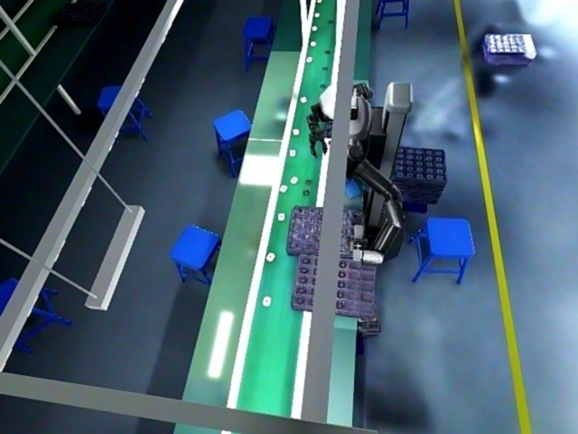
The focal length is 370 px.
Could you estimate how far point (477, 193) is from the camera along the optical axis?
3.10 m

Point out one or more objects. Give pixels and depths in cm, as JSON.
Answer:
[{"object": "stool", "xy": [452, 246], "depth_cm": 241.4}]

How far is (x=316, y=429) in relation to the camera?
69.0cm

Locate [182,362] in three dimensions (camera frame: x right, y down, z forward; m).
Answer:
(-0.752, 1.027, 2.610)

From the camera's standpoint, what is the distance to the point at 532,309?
258.5 centimetres

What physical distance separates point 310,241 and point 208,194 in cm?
151.0

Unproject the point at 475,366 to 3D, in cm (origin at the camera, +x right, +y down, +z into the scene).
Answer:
(123.2, 98.8, 243.4)

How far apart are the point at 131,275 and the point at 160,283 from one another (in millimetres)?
267

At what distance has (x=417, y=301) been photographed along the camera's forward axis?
2.68 meters

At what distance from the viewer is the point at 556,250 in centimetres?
278.9

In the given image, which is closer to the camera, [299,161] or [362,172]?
[362,172]

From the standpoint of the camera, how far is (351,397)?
1.76 m

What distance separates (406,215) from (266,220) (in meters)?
1.34

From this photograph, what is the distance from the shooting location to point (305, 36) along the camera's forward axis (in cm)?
307.7

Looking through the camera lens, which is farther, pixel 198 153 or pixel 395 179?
pixel 198 153

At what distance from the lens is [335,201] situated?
114.2 cm

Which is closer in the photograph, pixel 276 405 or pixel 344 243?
pixel 276 405

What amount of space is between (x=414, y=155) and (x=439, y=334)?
129.7 cm
